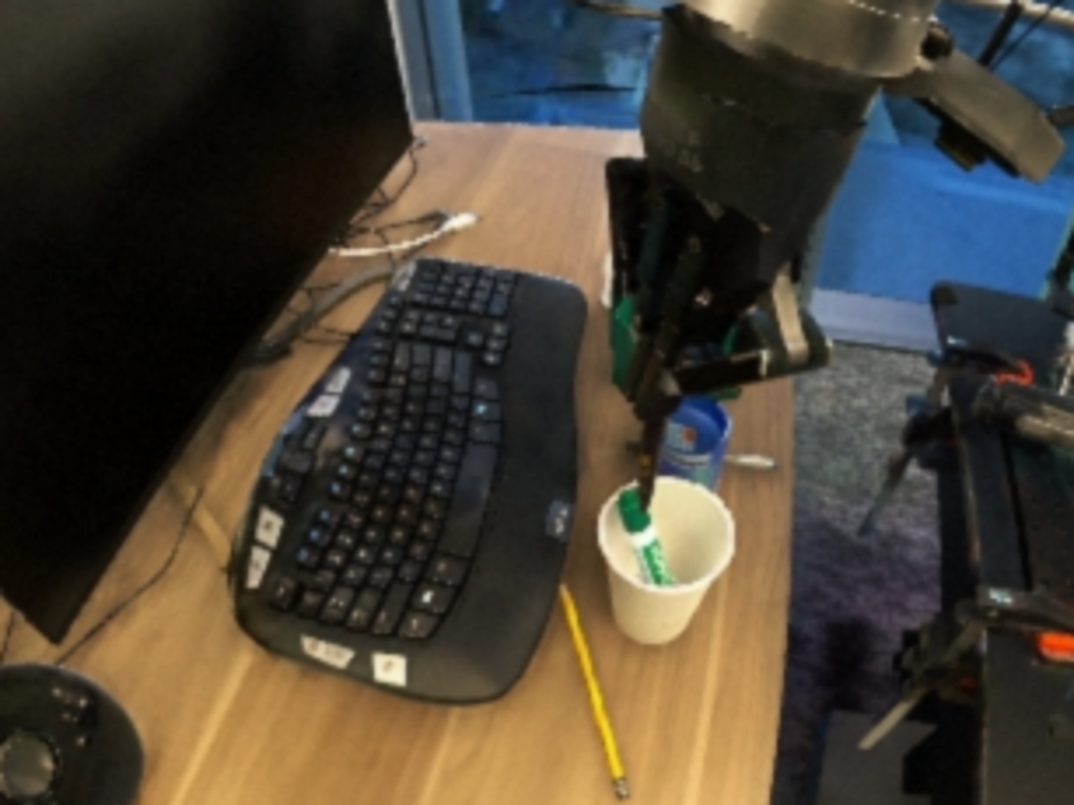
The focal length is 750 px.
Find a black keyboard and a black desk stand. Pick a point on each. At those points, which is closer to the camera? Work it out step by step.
Black keyboard: at (414, 442), depth ≈ 61.9 cm
Black desk stand: at (47, 799), depth ≈ 37.4 cm
Compare the depths: 37.4 < 61.9
Closer to the camera: black desk stand
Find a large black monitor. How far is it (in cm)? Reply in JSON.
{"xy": [218, 64], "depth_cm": 53.6}
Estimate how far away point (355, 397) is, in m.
0.66
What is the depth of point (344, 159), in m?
0.75
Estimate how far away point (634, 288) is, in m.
0.31
